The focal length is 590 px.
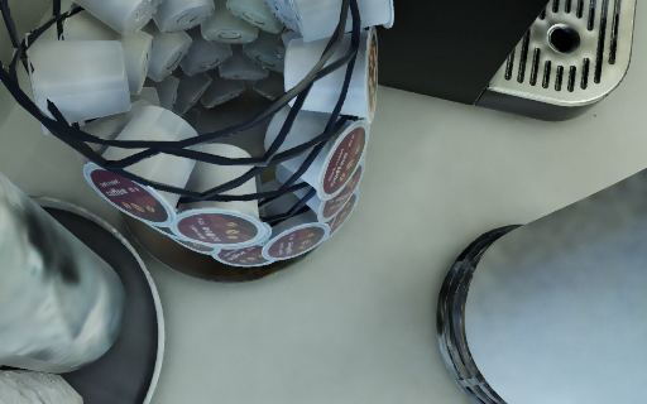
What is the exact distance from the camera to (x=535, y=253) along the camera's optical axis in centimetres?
33.5

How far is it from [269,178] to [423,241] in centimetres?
14.3

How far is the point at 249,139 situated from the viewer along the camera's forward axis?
1.642 ft

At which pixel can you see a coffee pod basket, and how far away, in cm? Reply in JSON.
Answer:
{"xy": [181, 136], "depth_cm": 29.3}

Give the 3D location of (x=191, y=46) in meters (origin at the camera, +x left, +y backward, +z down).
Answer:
(0.090, -0.398, -0.106)

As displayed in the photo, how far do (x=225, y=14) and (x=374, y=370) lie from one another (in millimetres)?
296

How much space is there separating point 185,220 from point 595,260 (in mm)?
198

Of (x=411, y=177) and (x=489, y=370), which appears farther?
(x=411, y=177)

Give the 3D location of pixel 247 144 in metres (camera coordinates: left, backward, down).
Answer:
(0.065, -0.499, -0.049)

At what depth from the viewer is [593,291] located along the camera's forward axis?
10.07 inches

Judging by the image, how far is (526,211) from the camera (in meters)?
0.52

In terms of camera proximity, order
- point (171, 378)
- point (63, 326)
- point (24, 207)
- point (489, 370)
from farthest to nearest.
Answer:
point (171, 378)
point (489, 370)
point (63, 326)
point (24, 207)

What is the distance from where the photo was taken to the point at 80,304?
14.42 inches

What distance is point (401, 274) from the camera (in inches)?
19.57

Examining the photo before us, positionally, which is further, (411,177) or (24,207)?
(411,177)

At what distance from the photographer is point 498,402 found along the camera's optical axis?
17.51 inches

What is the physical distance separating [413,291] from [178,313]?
19.6 centimetres

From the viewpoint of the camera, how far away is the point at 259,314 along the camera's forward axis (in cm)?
48.4
